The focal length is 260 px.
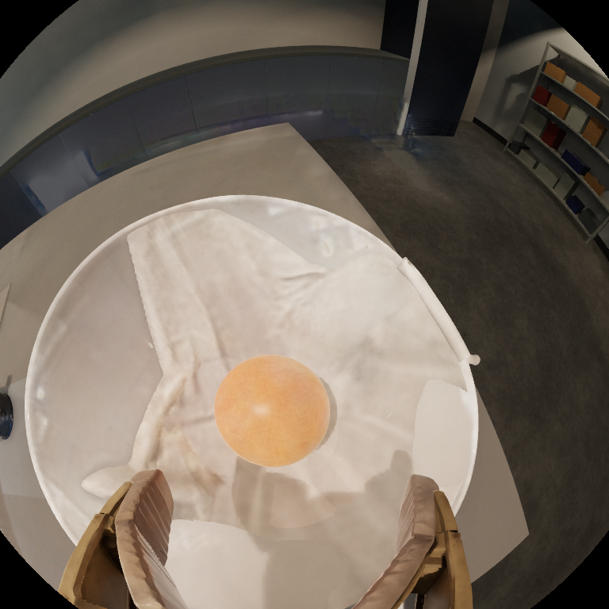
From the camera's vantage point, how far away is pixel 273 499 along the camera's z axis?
17.8cm

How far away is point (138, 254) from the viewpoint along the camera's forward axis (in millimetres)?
159

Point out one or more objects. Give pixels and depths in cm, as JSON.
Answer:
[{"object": "orange", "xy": [289, 416], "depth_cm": 14.6}, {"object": "white bowl", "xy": [109, 400], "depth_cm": 14.6}]

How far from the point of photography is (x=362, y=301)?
0.23 m

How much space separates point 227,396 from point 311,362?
0.10 m

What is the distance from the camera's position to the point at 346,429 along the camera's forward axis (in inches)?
8.44

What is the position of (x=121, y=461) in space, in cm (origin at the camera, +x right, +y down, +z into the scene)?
(-13.3, 11.5, 13.3)

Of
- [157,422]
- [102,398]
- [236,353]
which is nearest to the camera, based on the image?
[102,398]

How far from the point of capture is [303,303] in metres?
0.24

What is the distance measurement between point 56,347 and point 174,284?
4.15 inches

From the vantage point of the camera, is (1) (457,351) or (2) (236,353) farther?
(2) (236,353)

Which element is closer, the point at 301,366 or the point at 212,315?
the point at 301,366

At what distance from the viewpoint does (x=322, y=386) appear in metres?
0.18

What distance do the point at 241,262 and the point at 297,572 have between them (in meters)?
0.26

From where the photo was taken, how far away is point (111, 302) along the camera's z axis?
0.15m

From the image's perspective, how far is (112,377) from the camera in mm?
154

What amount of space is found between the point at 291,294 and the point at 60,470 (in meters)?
0.23

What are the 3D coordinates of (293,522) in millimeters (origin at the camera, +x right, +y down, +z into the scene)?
(-9, 178, 162)
